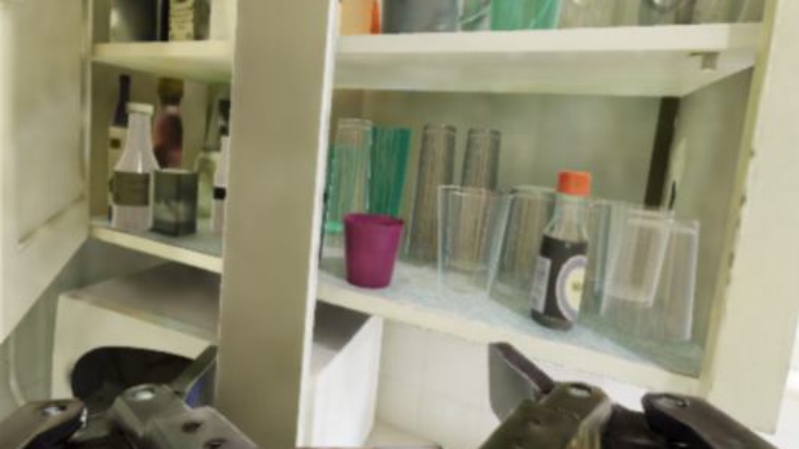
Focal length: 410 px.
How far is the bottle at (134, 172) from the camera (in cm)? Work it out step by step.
Actual size ≈ 21.2 cm
Edges: (125, 230), (147, 103)
Apparent size = √((147 - 125)² + (230 - 103)²) = 129 px
Depth = focal length × actual size / apparent size = 410 × 21.2 / 129 = 67.4 cm
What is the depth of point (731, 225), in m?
0.34
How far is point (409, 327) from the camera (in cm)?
77.8
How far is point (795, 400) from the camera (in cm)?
55.5
